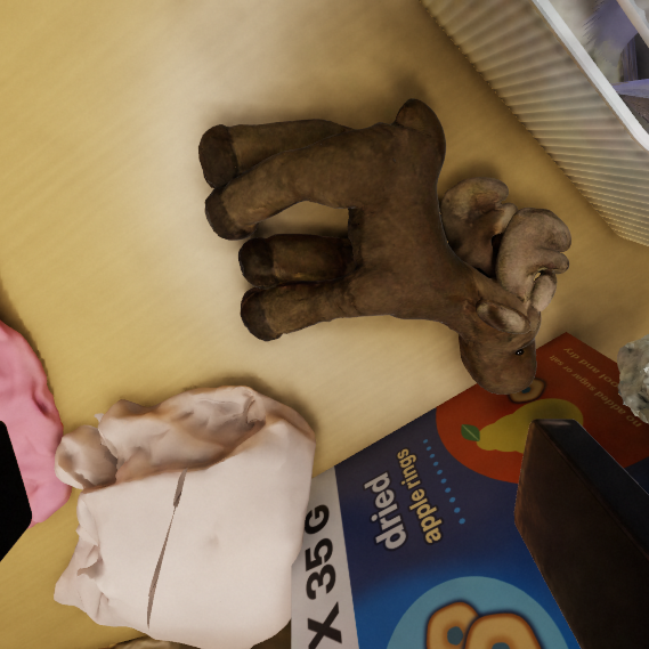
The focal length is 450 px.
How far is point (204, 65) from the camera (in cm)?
24.1
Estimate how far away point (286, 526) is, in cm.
28.2
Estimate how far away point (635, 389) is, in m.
0.184
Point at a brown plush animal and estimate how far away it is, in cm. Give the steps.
Location: (372, 164)
Edge pixels: (358, 316), (407, 100)
Apparent size = √((407 - 358)² + (316 - 100)²) = 221 px
True size ≈ 11.0 cm
Depth = focal length · true size / apparent size = 450 · 11.0 / 221 = 22.4 cm
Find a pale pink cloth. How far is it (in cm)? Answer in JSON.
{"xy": [240, 486], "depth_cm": 27.3}
